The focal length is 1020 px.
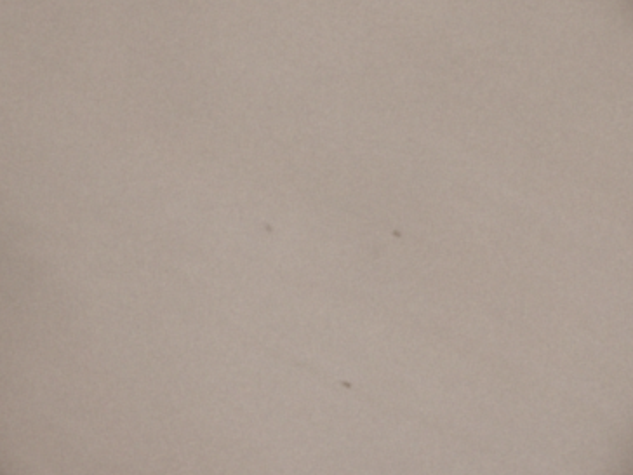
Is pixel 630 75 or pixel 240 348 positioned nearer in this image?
pixel 240 348

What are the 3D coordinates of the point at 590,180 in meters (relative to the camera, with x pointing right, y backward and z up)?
(0.064, -0.244, 0.013)

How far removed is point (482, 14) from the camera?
9.80 inches

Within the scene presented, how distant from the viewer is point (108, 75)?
235 millimetres

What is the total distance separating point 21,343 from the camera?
8.66 inches

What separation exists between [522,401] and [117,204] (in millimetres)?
101

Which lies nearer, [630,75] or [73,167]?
[73,167]

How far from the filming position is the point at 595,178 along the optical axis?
9.60 inches

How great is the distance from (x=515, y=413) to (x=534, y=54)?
8.6cm

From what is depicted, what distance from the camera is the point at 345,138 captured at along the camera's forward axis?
0.24 m

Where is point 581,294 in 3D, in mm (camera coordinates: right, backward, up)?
(61, -238, -13)

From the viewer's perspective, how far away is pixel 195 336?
0.23 metres

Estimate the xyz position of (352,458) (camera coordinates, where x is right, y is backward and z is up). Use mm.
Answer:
(8, -224, -48)

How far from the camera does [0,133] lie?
0.23 metres

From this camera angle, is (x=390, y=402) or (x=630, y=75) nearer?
(x=390, y=402)

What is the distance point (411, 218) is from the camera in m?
0.24

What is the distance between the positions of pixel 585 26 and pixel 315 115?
0.231ft

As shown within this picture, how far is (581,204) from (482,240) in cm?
2.6

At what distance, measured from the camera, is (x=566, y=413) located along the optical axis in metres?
0.23

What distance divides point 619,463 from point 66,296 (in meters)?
0.13

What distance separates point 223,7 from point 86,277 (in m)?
0.07
